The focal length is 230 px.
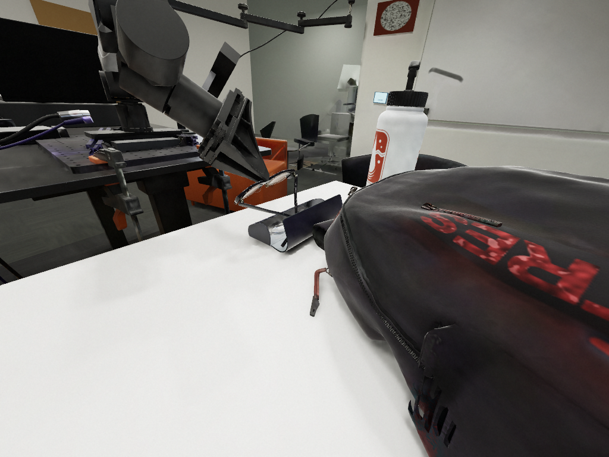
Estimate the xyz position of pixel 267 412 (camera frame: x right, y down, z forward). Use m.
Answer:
(-0.029, 0.141, 0.175)

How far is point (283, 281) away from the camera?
12.03 inches

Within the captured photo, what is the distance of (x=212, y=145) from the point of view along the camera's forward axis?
1.021ft

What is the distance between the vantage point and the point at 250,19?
884 millimetres

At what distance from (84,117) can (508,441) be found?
794 mm

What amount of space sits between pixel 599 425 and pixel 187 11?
115.5cm

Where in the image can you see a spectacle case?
(303, 222)

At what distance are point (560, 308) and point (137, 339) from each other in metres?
0.32

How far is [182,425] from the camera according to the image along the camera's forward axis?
16.5 centimetres

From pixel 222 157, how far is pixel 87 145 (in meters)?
0.35

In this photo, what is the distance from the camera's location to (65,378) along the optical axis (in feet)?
0.62

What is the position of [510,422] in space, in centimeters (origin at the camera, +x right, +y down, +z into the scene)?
(8.5, 8.0, 9.4)

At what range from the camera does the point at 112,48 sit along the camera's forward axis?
0.27 metres

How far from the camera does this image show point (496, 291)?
0.406ft

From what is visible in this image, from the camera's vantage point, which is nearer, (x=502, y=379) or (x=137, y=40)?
(x=502, y=379)

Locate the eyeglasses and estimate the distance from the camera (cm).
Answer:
(276, 178), 39.7 cm

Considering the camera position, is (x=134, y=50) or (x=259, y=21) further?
(x=259, y=21)

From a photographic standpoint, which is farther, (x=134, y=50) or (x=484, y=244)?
(x=134, y=50)

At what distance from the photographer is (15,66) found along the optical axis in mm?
787
